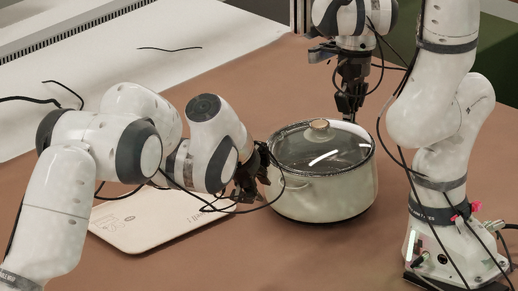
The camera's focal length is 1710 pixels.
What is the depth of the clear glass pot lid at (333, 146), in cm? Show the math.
Physical size ~ 22.6 cm
Edge pixels: (268, 146), (372, 146)
Size in the image = 372 - 268 = 104 px
Depth = focal length * physical size / size in the image = 1710 * 22.6 / 104 = 371.6 cm
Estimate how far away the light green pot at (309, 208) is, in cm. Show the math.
Physical size ~ 24.1 cm
Edge pixels: (272, 209), (376, 168)
Size in the image = sqrt((376 - 272)**2 + (209 - 168)**2) = 112 px
Depth = focal length * physical size / size in the image = 1710 * 24.1 / 112 = 368.0 cm
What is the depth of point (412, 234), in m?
3.467
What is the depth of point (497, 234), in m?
3.579
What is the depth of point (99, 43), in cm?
456.5
